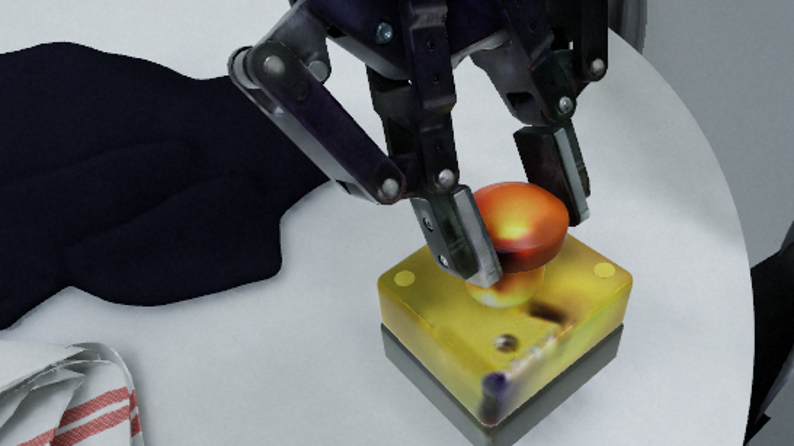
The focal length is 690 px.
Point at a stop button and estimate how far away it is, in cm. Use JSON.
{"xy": [546, 310], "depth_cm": 25.4}
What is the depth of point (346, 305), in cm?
40.2
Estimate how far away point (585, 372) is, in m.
0.283
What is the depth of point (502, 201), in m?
0.242
